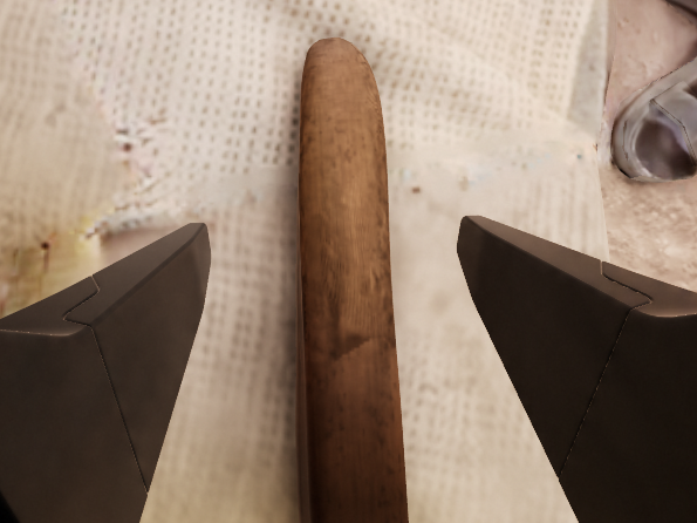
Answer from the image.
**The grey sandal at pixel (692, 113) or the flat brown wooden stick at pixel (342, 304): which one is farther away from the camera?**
the grey sandal

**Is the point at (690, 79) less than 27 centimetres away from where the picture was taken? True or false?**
false

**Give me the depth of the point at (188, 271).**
8.8 centimetres

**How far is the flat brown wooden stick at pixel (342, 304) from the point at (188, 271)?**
7.1 centimetres

